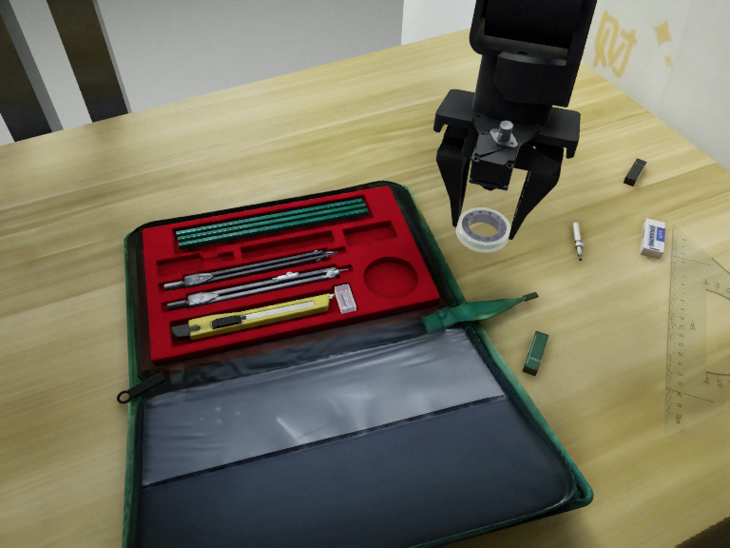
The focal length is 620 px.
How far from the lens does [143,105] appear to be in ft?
6.61

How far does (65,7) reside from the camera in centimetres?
67.1

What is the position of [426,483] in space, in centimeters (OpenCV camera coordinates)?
(3.9, 13.4, 39.4)

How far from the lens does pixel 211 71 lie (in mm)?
2154

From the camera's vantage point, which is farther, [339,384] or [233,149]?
[233,149]

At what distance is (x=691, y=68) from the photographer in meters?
0.67

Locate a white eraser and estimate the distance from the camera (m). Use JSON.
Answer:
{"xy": [654, 245], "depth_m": 0.576}

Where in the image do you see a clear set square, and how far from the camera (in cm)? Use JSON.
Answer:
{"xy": [682, 405], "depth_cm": 47.4}

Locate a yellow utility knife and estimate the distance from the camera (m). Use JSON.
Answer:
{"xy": [231, 323], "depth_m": 0.500}

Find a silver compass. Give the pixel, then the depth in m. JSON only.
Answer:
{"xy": [199, 300], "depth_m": 0.516}

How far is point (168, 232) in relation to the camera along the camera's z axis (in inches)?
22.37

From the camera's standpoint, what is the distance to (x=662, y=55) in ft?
2.29

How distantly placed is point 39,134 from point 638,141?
718 millimetres

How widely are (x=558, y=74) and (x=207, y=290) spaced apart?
32.3 cm

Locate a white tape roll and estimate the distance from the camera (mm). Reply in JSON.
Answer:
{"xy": [465, 233], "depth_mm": 506}

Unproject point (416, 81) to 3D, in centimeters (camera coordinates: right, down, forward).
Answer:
(6.5, -24.2, 77.5)

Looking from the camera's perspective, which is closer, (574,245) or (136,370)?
(136,370)

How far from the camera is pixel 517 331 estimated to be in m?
0.52

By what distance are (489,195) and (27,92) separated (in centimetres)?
54.8

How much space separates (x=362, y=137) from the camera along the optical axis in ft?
2.29

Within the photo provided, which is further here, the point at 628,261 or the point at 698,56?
the point at 698,56

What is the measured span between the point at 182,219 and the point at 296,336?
173mm
